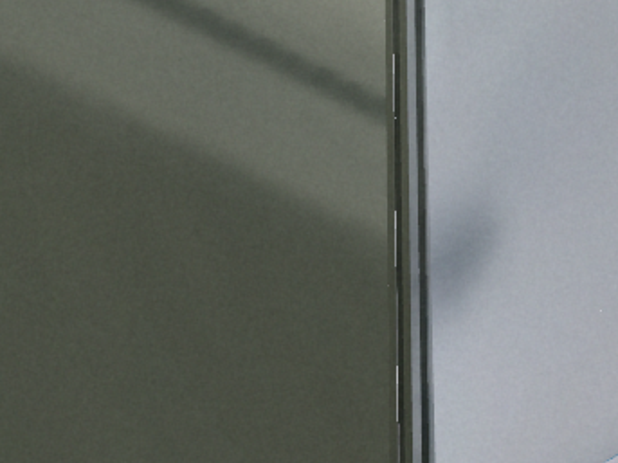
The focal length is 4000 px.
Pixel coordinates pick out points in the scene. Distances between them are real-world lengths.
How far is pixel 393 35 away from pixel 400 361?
1.131 ft

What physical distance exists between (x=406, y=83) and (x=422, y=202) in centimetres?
11.8

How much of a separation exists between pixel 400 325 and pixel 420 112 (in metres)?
0.23

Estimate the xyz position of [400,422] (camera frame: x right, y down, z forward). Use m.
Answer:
(0.077, 0.160, 3.357)

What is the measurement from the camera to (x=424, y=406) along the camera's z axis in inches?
132.45

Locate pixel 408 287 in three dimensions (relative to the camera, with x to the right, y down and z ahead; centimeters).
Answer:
(8.4, 4.8, 341.3)

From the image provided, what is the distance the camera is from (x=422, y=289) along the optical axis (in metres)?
3.43

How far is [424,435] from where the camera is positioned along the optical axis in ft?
10.98

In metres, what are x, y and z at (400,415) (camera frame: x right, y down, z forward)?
(0.077, 0.154, 3.361)

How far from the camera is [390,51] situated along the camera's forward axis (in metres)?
3.58

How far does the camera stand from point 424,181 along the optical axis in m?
3.49

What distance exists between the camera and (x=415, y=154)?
349.7cm

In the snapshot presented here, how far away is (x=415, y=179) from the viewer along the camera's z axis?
11.422ft

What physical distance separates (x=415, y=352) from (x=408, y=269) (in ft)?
0.28

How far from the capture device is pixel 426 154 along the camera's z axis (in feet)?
11.51

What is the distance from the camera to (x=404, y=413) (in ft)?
10.98

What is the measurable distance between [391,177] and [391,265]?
9.3 cm
